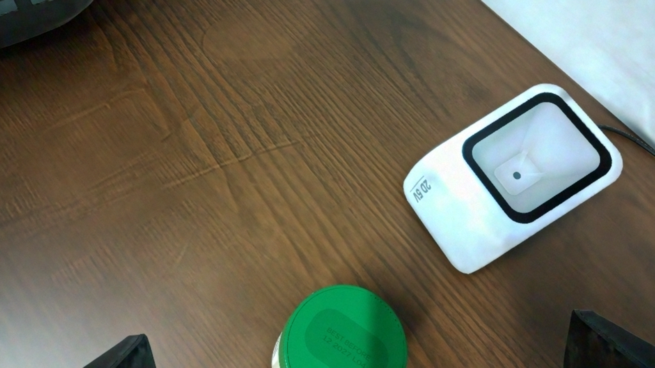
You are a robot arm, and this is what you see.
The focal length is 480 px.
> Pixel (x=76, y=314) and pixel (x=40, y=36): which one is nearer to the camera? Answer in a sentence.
Pixel (x=76, y=314) is nearer the lens.
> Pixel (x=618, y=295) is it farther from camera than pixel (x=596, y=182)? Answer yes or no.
yes
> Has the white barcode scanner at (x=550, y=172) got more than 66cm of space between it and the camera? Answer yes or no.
no
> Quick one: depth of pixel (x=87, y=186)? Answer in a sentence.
That's 35.4cm.
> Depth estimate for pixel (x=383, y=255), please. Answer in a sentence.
Pixel (x=383, y=255) sits about 37.1cm away.
